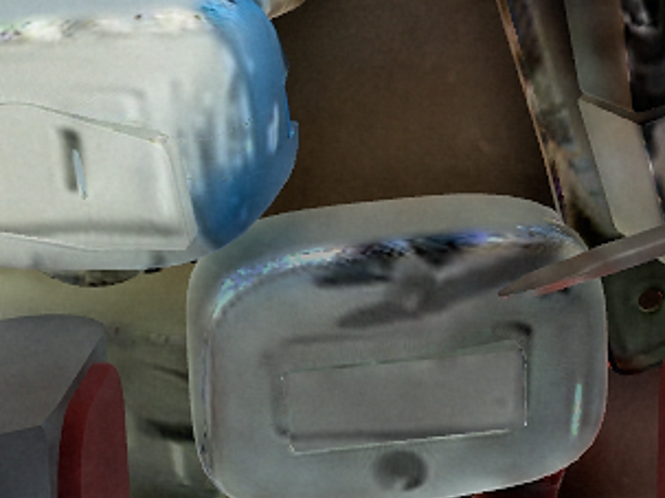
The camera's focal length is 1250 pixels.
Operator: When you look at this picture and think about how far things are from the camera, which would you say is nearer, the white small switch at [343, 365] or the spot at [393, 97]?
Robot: the white small switch at [343, 365]
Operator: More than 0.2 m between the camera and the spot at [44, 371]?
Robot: no
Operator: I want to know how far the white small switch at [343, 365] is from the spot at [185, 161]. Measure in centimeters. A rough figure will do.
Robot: about 3 cm
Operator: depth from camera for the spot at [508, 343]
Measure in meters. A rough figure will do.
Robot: about 0.17 m
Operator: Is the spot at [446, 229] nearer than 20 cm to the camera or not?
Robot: yes
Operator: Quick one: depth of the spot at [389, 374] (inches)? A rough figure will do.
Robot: about 7 in
